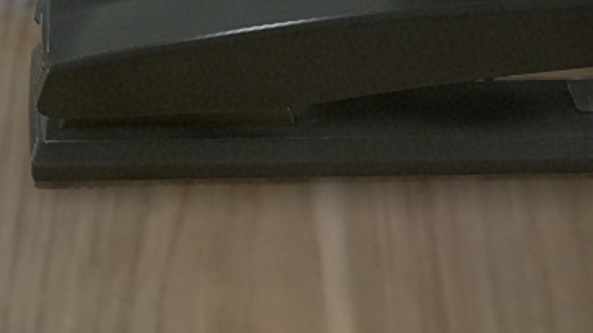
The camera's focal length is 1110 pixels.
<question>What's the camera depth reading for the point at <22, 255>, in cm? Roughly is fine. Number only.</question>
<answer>24</answer>
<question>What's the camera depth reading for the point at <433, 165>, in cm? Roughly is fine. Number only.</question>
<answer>27</answer>
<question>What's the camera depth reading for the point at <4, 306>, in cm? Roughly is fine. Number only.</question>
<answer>24</answer>
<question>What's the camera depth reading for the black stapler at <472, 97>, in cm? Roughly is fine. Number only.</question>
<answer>28</answer>
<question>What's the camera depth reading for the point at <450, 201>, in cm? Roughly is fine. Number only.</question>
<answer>27</answer>
